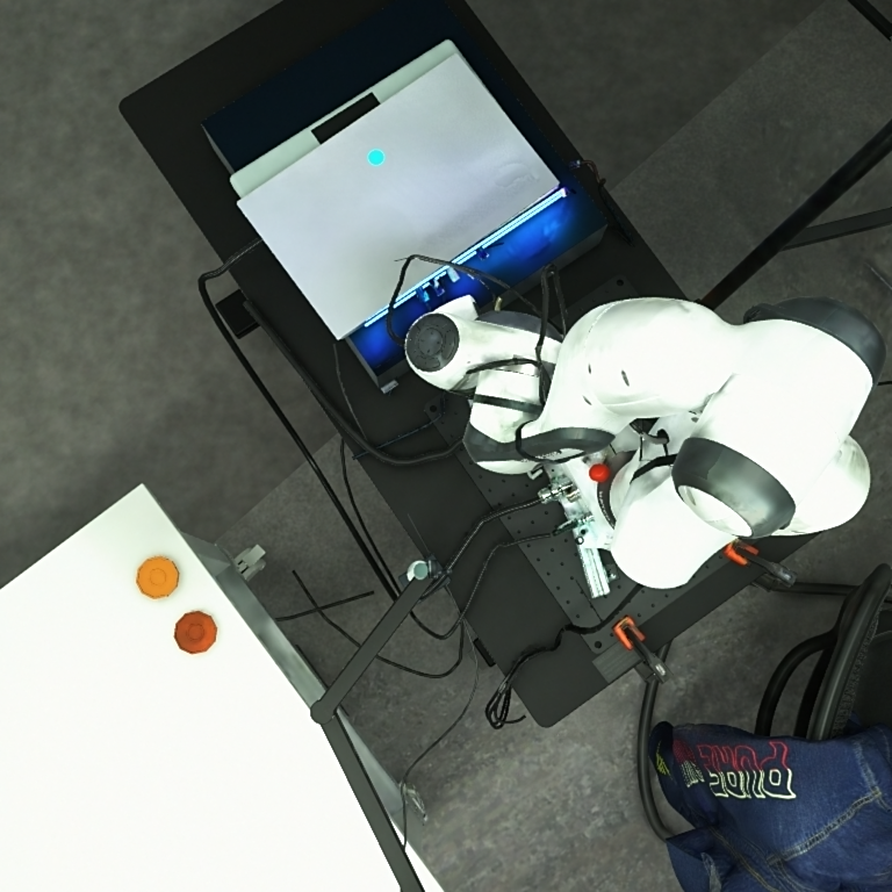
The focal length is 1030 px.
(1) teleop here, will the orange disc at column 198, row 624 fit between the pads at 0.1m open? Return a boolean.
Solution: True
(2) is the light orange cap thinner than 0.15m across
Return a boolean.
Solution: True
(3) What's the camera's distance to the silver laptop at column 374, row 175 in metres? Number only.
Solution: 1.50
